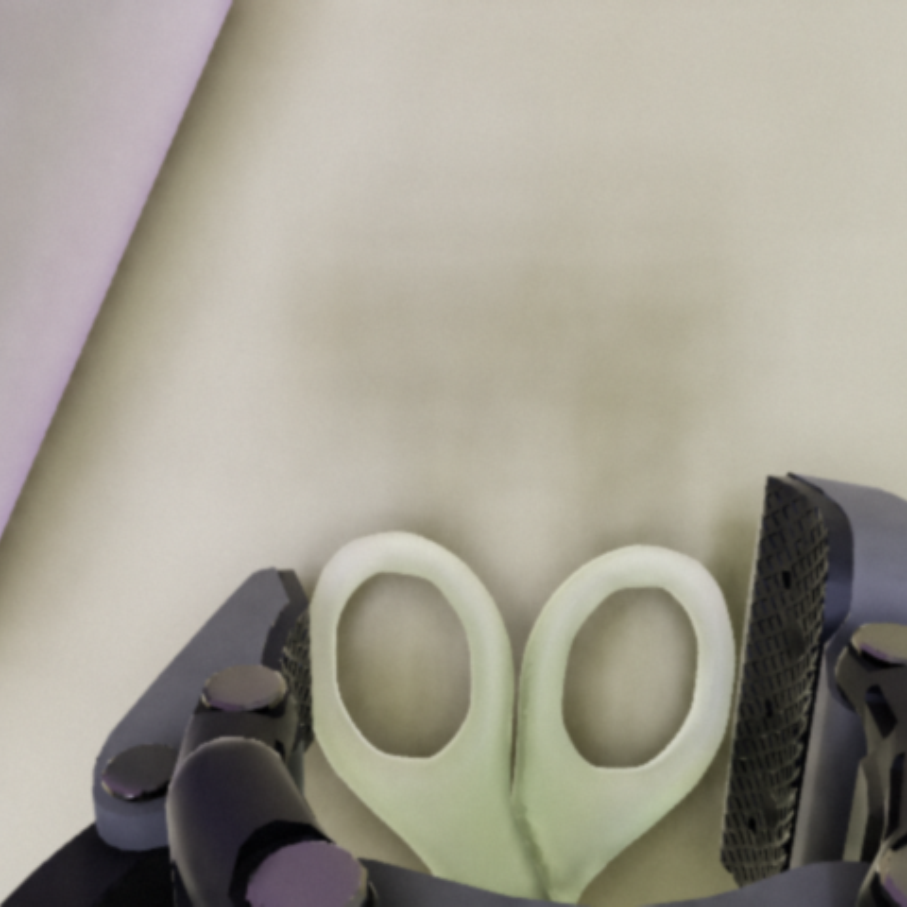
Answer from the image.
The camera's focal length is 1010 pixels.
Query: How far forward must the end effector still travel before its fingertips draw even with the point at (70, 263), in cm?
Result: The fingertips would draw even with the point at (70, 263) after a forward move of 1.3cm.
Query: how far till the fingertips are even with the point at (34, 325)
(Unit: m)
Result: Along the gripper's pointing direction, the point at (34, 325) lies ahead of the fingertips by 0.007m.
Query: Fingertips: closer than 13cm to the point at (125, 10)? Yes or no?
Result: yes
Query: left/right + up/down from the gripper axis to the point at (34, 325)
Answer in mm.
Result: The in-plane displacement from the gripper axis to the point at (34, 325) amounts to 70mm to the left and 40mm up.
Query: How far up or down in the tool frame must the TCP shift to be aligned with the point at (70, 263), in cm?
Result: The gripper's vertical error to the point at (70, 263), expressed in its own frame, is 4.8cm up.
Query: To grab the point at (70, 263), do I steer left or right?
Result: With respect to the fingers, the point at (70, 263) is located on the left.
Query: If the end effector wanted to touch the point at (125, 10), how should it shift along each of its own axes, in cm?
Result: In the end effector's own frame, reaching the point at (125, 10) takes a move of 5.4cm to the left, 8.2cm up and 1.1cm forward.
